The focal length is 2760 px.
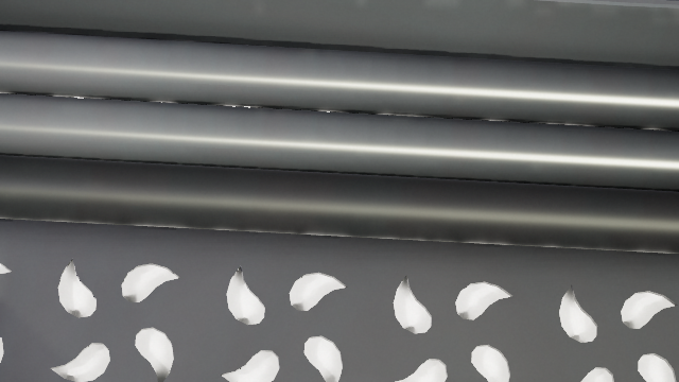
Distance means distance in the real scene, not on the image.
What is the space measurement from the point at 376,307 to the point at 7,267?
74 millimetres

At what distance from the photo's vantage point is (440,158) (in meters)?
0.555

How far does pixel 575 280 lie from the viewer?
0.563 meters

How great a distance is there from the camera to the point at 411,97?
55.9 centimetres

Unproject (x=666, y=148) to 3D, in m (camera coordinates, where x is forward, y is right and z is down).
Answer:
(0.559, 0.066, -0.009)

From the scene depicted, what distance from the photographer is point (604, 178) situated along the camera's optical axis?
0.559 meters

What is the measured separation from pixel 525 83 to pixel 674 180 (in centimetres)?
3.6

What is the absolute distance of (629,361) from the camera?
22.00 inches

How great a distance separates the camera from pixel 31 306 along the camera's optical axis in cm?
55.0

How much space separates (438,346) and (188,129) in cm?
6.7

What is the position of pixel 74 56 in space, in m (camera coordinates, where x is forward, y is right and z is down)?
(0.552, -0.053, -0.027)

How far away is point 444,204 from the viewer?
0.551 metres

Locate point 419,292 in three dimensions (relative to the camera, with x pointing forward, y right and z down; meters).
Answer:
(0.559, 0.016, 0.020)

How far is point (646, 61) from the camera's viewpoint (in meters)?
0.569

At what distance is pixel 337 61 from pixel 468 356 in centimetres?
6.5

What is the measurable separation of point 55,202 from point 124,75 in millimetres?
30

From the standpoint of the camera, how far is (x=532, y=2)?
0.534 meters

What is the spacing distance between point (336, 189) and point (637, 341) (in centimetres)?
6.9
